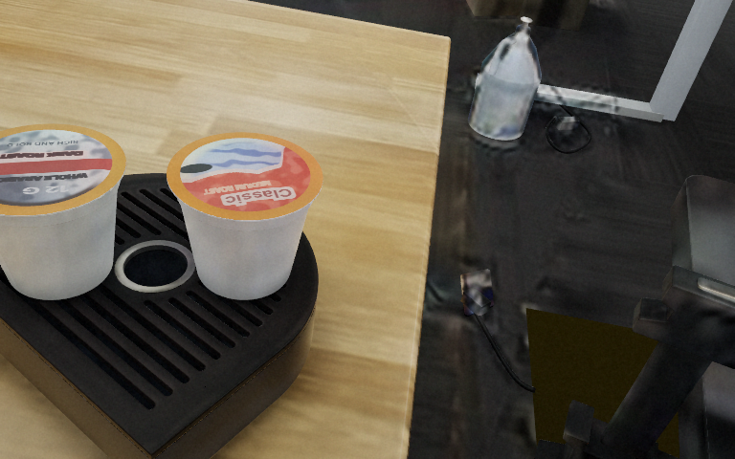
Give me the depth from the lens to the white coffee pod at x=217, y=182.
It's roughly 213 mm from the lens.
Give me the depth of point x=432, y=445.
It's roughly 1091 mm from the lens.
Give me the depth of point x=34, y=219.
It's roughly 194 mm from the lens.
